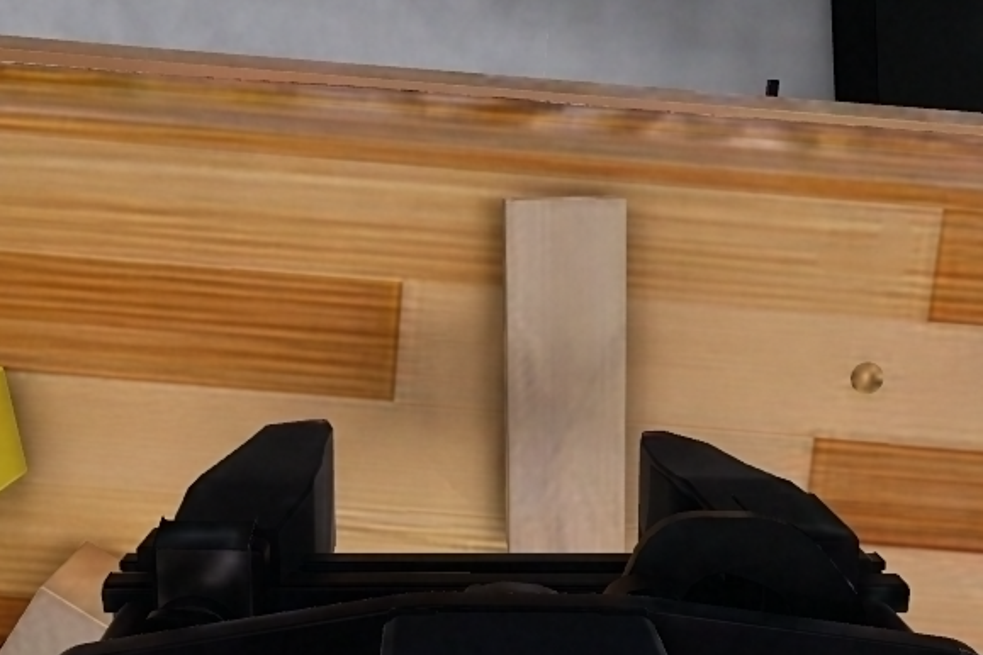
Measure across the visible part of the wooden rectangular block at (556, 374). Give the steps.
Real size ≈ 3.0 cm
Edges: (504, 374), (626, 374)
Size in pixels = 626 - 504 = 122 px
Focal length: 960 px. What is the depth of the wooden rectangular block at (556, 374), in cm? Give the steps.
Depth = focal length · real size / size in pixels = 960 · 3.0 / 122 = 23.6 cm
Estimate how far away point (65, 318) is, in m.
0.248
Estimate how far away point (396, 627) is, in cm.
9.7
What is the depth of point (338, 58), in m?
0.767
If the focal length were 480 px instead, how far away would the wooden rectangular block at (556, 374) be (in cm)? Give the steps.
Depth = focal length · real size / size in pixels = 480 · 3.0 / 122 = 11.8 cm
